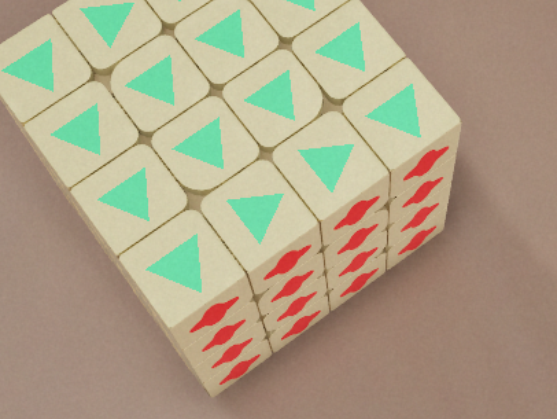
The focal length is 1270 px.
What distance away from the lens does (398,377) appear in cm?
25.7

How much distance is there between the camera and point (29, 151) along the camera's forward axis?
27.9 cm

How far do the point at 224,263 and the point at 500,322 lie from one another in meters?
0.077

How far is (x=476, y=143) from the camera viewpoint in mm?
273

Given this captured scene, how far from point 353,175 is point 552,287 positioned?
7.1 cm

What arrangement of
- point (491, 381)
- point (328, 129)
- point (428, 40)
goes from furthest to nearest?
point (428, 40)
point (491, 381)
point (328, 129)

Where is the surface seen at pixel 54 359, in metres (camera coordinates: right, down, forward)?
(-0.046, 0.031, 0.263)

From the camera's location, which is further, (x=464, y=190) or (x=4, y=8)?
(x=4, y=8)

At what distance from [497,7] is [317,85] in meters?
0.083

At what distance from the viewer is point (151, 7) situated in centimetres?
22.4

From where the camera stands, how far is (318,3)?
8.71 inches

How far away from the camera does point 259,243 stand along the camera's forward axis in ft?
0.680

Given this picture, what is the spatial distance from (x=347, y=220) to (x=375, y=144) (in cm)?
1.4

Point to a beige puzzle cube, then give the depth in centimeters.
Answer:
(251, 220), 20.9 centimeters

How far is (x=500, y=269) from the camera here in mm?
263

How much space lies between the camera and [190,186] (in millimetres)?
212

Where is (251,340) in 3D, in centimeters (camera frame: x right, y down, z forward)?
(-0.5, 2.5, 24.0)
